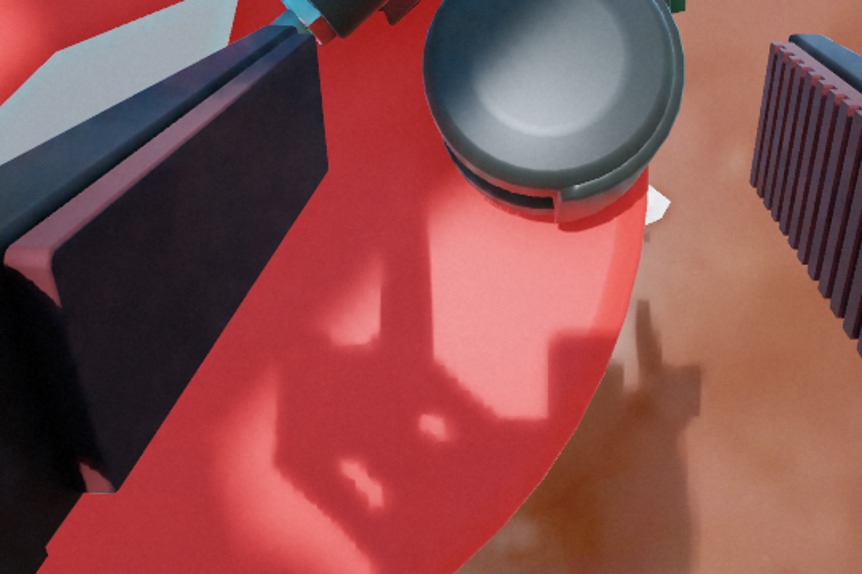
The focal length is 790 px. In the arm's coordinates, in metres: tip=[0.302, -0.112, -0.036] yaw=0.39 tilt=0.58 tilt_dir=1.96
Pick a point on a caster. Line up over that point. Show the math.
Caster: pixel (547, 34)
Spot straight below the gripper: (537, 143)
Offset right in the picture ≈ 0.002 m
Offset up in the picture ≈ 0.021 m
Picture right, in the arm's axes = (cos(yaw), sin(yaw)) = (cos(0.39), sin(0.39)) = (0.925, 0.380)
Picture up, in the arm's axes = (-sin(yaw), cos(yaw)) = (-0.380, 0.925)
Move = offset right × picture right + offset up × picture up = 0.002 × (0.925, 0.380) + 0.021 × (-0.380, 0.925) = (-0.006, 0.020) m
Goal = tip + move = (0.302, -0.112) + (-0.006, 0.020) = (0.296, -0.092) m
Distance to move = √((-0.006)² + 0.020²) = 0.021 m
Lined up already (within 0.02 m)? 0.021 ≥ 0.02, so no
